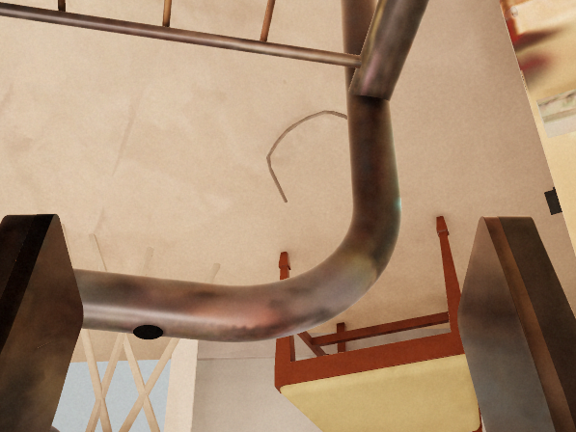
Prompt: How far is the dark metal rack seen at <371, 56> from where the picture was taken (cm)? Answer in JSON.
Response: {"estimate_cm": 22.7}

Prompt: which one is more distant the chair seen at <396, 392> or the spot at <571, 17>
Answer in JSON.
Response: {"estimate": "chair seen at <396, 392>"}

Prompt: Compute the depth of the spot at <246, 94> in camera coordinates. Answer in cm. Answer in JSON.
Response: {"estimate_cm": 166.2}

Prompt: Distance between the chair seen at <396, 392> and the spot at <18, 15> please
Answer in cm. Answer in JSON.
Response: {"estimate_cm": 171.3}

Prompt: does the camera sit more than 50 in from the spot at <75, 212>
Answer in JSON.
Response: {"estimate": true}

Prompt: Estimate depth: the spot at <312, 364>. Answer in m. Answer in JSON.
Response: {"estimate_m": 1.837}

